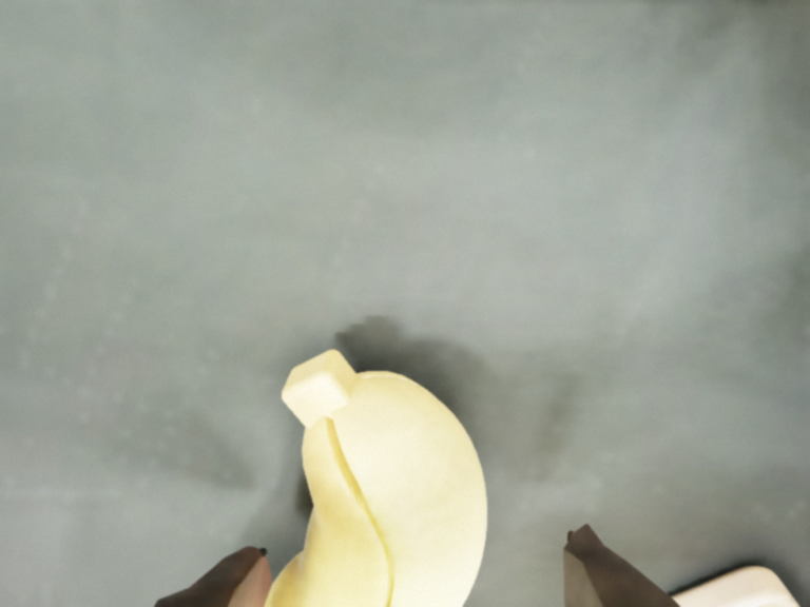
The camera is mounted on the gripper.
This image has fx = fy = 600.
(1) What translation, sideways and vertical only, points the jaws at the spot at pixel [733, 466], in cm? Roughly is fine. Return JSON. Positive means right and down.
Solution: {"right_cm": 7, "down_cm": -1}
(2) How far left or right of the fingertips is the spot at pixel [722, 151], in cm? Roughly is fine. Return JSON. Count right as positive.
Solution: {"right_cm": 5}
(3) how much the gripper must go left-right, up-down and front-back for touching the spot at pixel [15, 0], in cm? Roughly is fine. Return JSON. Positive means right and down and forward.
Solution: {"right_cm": -6, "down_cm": -10, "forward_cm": 1}
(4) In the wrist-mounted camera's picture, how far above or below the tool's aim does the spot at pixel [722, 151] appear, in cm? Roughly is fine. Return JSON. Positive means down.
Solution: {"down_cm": -8}
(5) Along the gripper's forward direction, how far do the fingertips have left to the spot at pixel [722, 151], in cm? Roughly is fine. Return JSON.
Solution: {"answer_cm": 1}
